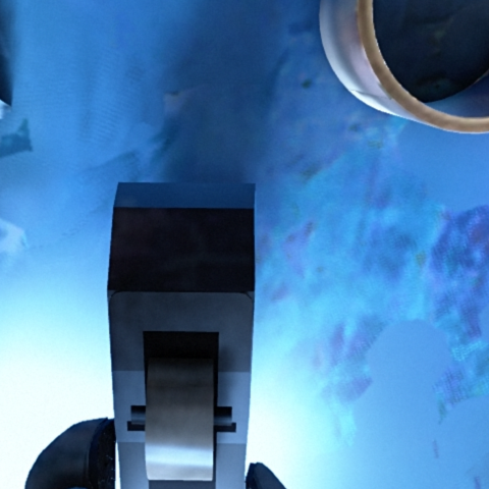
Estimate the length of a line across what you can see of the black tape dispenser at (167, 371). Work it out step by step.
Real size ≈ 4.2 cm
Edges: (111, 371), (251, 373)
Size in the image = sqrt((251 - 111)^2 + (373 - 371)^2) = 140 px
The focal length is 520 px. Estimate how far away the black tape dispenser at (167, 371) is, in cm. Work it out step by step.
Depth = focal length * real size / size in the image = 520 * 4.2 / 140 = 15.6 cm
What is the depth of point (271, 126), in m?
0.22
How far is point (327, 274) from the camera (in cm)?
23.8
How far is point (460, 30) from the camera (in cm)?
21.1
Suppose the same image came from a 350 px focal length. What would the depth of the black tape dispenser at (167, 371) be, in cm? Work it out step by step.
Depth = focal length * real size / size in the image = 350 * 4.2 / 140 = 10.5 cm
